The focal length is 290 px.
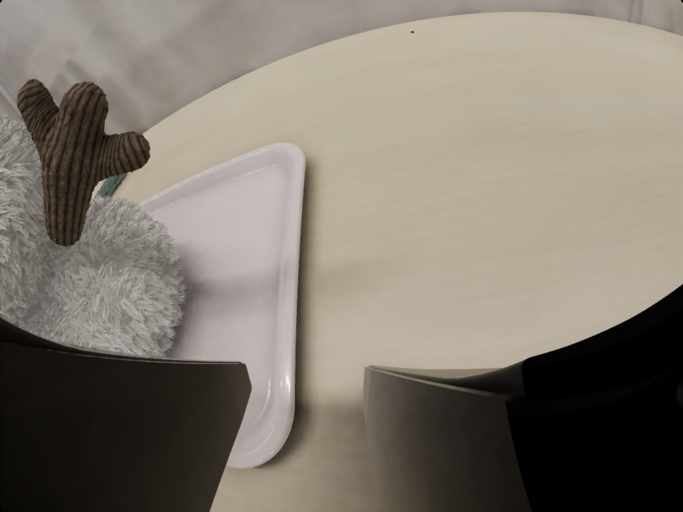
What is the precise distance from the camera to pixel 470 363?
10.3 centimetres

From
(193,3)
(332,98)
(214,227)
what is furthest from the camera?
(193,3)

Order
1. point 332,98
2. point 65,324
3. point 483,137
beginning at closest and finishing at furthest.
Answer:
point 65,324, point 483,137, point 332,98

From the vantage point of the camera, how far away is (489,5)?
0.837 ft

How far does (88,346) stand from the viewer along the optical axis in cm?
9.3

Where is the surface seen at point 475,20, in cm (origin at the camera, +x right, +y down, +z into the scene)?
(15.4, -27.2, 23.6)

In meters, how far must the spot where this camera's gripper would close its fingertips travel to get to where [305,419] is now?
0.046

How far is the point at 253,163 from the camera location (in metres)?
0.197

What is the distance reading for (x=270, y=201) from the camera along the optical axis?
178 millimetres

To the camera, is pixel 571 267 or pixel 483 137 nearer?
pixel 571 267

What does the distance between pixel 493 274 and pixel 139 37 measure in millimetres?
513

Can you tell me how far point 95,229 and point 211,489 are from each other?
0.126 m

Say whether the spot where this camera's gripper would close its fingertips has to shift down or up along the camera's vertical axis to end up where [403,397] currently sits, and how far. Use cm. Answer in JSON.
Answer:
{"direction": "up", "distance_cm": 1.8}

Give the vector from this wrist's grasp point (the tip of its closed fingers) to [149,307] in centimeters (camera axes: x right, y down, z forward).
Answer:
(-7.8, -1.3, 3.1)

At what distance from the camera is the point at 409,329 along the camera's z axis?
11.8cm

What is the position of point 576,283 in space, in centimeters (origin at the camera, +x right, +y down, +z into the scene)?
(10.4, 1.2, 10.0)

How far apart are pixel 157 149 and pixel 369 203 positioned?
32.8 centimetres

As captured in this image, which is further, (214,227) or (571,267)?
(214,227)

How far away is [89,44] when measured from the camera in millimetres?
257

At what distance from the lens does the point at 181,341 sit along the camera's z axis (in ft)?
0.496

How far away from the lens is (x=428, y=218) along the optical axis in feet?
0.459

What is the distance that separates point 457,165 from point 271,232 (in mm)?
112

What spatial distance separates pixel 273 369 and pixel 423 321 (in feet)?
0.231

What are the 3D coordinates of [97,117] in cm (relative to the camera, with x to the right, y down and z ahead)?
(-7.1, -4.0, 5.7)

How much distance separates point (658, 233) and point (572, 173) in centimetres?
6.2

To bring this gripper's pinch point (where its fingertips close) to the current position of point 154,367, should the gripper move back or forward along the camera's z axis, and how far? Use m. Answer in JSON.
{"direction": "back", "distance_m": 0.045}

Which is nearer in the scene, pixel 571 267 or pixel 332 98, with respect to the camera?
pixel 571 267
